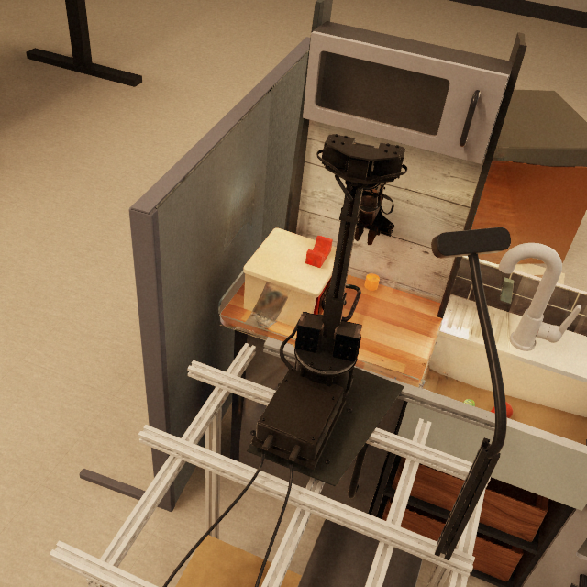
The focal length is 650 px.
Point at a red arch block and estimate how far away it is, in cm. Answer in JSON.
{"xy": [324, 245], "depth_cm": 122.4}
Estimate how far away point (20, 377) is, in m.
1.759
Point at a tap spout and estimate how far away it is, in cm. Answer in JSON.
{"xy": [537, 252], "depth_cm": 110.7}
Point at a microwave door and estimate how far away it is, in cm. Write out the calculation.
Position in the image: (449, 100)
Edges: (307, 72), (495, 119)
Span in the image = sqrt((495 - 307)**2 + (119 - 72)**2) = 194 px
Real span ~ 31.7 cm
Depth = focal length * real span / span in the image = 650 * 31.7 / 194 = 106.2 cm
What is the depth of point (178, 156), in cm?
273.9
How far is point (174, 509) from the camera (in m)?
1.501
